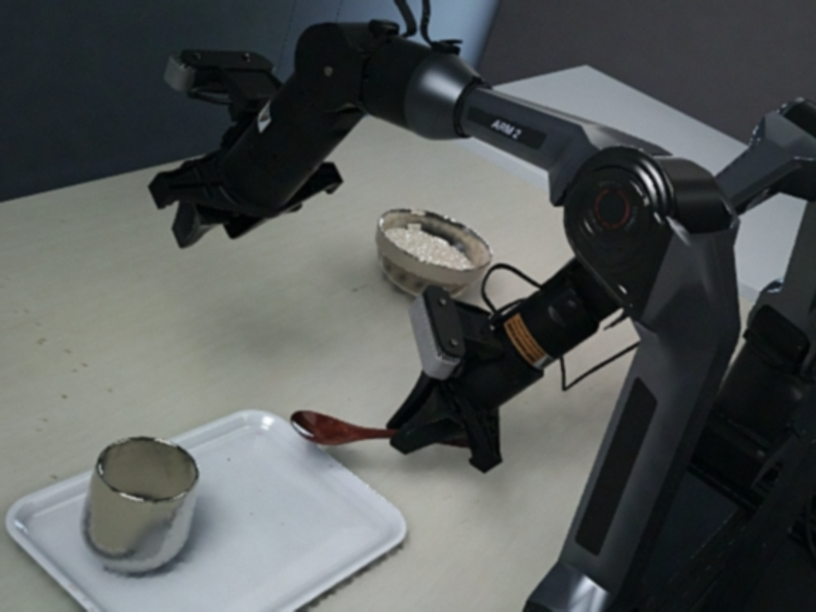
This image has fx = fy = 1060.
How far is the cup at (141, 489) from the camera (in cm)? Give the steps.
Real size ≈ 9.4 cm
Edge pixels: (125, 572), (152, 437)
Apparent size = √((152 - 125)² + (572 - 437)²) = 138 px
Distance = focal length × real size / apparent size = 1060 × 9.4 / 138 = 72.2 cm
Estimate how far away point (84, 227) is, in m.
1.130
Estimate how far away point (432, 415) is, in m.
0.876
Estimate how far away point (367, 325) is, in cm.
116.7
